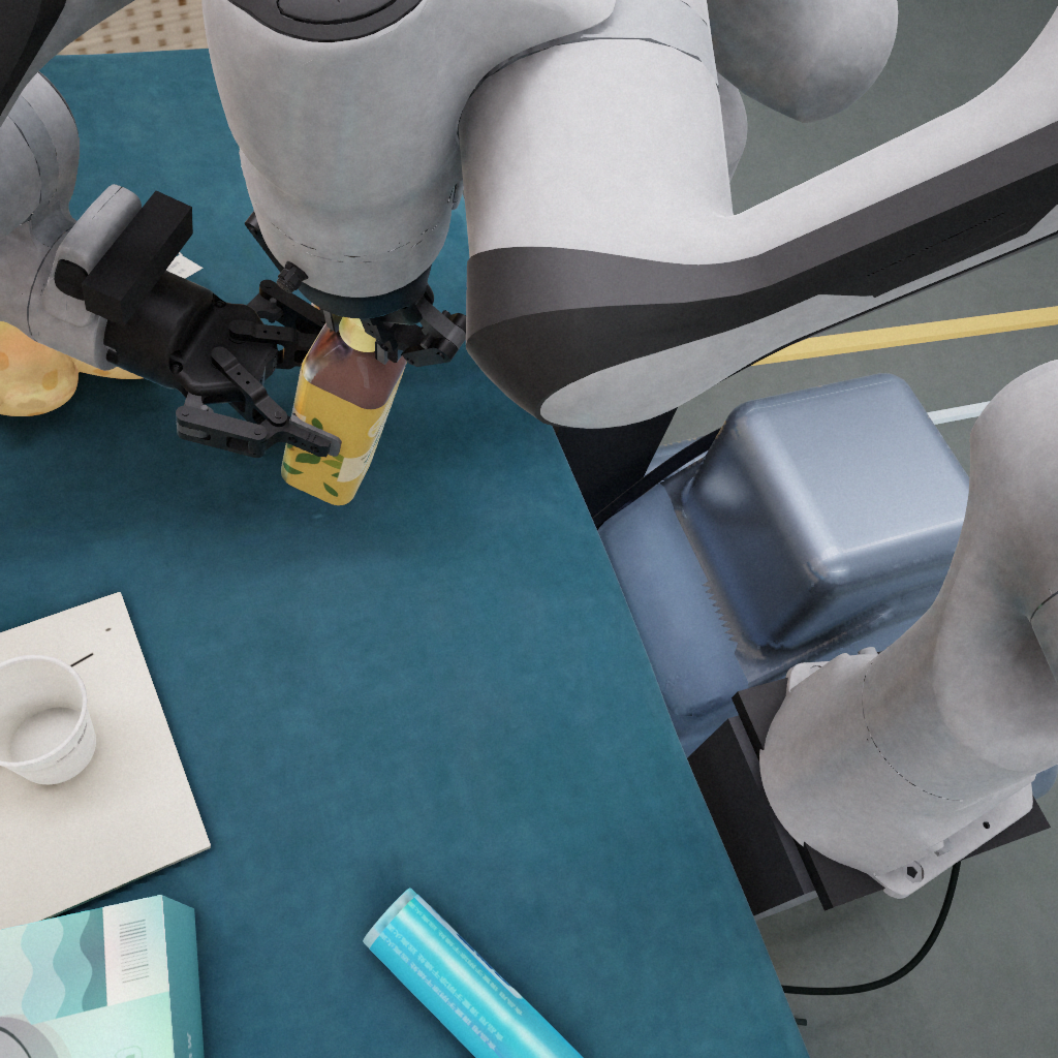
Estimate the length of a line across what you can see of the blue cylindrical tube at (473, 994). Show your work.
Physical size ~ 4.4 cm
Edge pixels: (444, 1024), (495, 972)
Apparent size = sqrt((495 - 444)**2 + (1024 - 972)**2) = 73 px
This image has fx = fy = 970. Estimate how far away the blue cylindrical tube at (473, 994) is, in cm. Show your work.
Distance from the camera = focal length * physical size / apparent size = 970 * 4.4 / 73 = 58.5 cm
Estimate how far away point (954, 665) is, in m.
0.547
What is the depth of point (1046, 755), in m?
0.549
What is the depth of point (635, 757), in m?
0.746
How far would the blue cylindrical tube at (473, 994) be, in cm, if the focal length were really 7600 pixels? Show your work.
Distance from the camera = focal length * physical size / apparent size = 7600 * 4.4 / 73 = 458.1 cm
